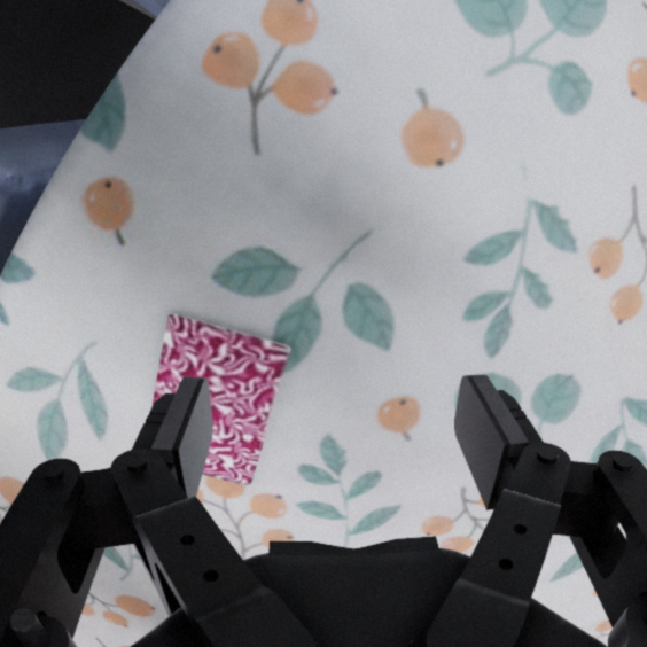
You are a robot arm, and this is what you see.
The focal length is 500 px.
Aligning with the point at x=102, y=312. Lateral correction? Vertical correction?
A) right by 10.1 centimetres; up by 0.0 centimetres
B) left by 10.1 centimetres; up by 0.0 centimetres
Answer: B
How far should I advance the hand so its fingertips are level with the point at x=102, y=312?
A) 28.1 centimetres
B) 13.8 centimetres
C) 6.8 centimetres
D) 57.2 centimetres
Answer: C
The point at x=115, y=646 vs. the point at x=452, y=507 — which is nearer the gripper?
A) the point at x=452, y=507
B) the point at x=115, y=646
Answer: A
